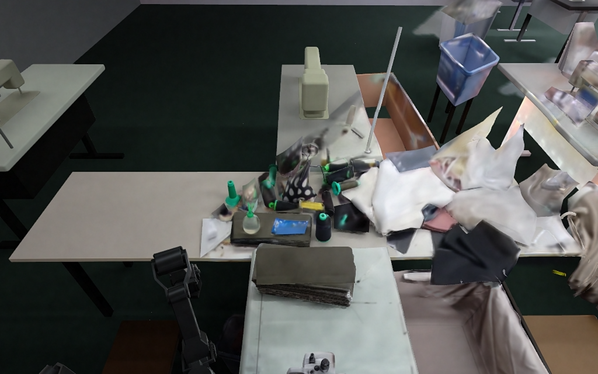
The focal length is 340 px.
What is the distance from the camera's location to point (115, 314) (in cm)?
189.9

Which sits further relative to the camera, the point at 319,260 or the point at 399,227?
the point at 399,227

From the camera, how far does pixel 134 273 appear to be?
2088mm

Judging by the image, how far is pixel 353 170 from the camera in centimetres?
167.1

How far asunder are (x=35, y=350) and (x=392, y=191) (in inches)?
76.83

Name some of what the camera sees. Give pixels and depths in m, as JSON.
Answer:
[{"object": "grey thread cone", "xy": [365, 163], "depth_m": 1.664}]

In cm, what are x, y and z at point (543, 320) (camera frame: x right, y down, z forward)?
(100.5, 54.9, 140.8)

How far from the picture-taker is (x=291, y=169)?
5.237 feet

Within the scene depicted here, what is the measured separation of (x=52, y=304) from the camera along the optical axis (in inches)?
76.25

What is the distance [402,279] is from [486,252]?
34.8 centimetres

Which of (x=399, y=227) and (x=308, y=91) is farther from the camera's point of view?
(x=308, y=91)

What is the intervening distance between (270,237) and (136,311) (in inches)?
42.45

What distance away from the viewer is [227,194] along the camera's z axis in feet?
5.189

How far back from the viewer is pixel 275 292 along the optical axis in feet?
3.811

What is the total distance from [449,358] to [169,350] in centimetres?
108.5

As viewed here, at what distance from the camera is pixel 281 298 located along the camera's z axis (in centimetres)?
116.4

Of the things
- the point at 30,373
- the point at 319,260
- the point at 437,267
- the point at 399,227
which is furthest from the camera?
the point at 30,373

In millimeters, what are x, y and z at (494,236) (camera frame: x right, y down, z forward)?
(776, 198, 1357)
